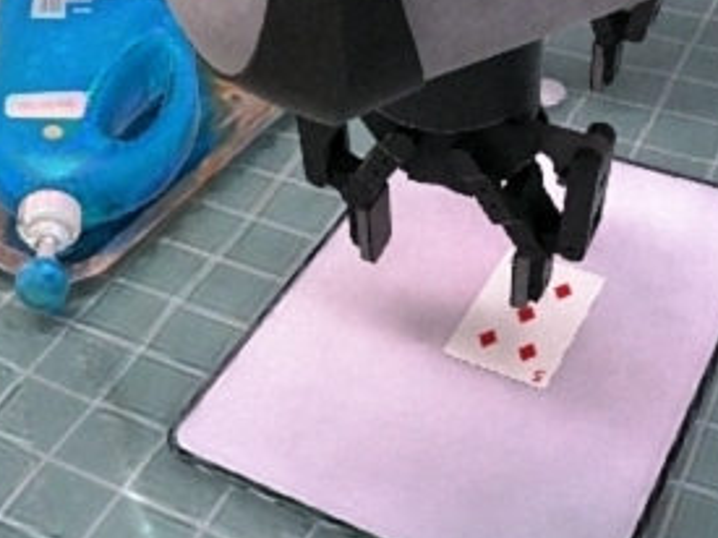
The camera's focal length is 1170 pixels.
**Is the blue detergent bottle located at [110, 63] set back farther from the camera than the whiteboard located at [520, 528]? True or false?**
true

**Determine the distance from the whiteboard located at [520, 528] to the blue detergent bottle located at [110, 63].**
Approximately 37.9 cm.

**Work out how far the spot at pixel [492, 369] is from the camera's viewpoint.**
59.7 cm.

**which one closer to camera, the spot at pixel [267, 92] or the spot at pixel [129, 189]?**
The closer one is the spot at pixel [267, 92].

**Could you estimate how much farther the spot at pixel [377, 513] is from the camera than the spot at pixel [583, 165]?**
About 8.3 cm.

